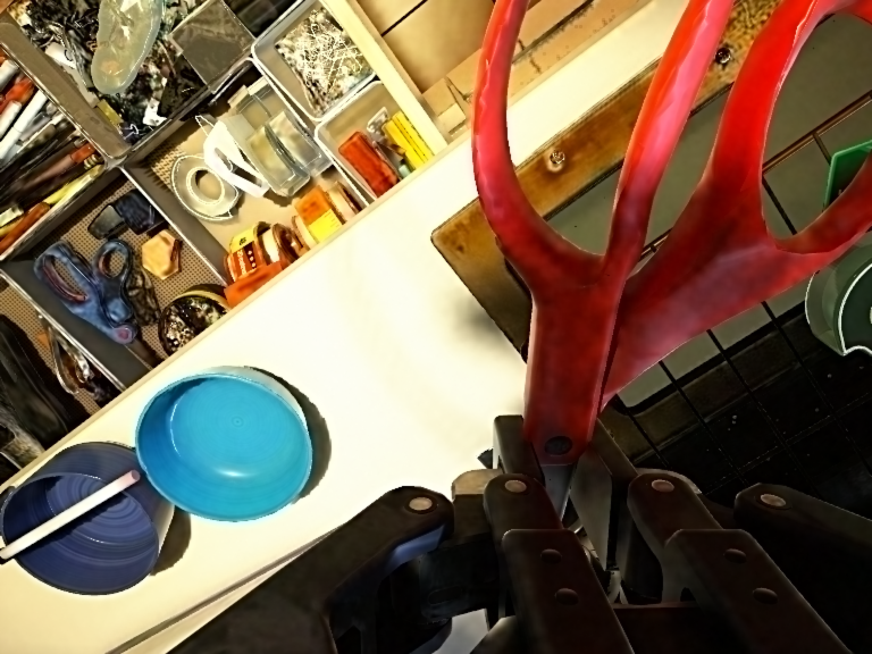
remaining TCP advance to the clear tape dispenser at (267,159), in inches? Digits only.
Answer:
15.9
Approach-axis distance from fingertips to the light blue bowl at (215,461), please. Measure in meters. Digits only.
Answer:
0.296
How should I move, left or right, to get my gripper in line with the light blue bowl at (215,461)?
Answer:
left
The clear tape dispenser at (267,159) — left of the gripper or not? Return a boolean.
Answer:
True
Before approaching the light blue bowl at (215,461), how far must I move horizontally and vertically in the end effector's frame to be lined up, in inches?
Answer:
7.2 to the left; 5.6 down
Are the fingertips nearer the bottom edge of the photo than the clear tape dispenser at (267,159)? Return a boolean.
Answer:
True
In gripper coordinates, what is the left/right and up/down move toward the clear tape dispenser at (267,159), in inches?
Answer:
6.1 to the left; 3.0 up
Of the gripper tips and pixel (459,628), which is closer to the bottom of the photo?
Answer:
Pixel (459,628)
